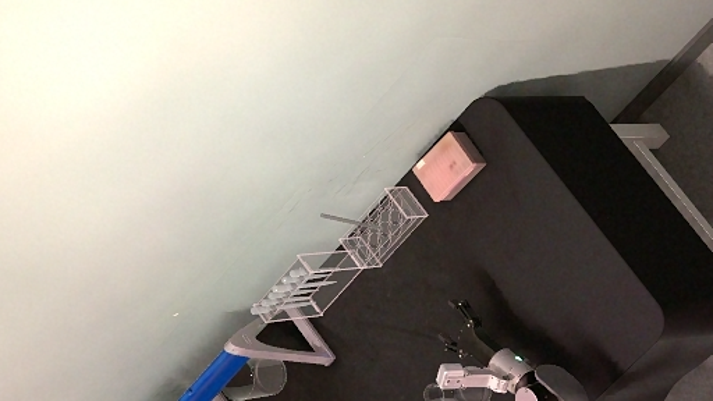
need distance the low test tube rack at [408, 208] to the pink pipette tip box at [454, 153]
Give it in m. Approximately 0.15 metres.
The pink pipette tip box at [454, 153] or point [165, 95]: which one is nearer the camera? The closer one is point [165, 95].
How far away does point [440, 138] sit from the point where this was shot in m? About 4.33 metres from the camera.
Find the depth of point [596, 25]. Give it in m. Roughly 4.36 metres.
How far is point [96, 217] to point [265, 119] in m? I'd say 0.34 metres.
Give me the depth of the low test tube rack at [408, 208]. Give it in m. Roughly 4.32 metres from the viewpoint.
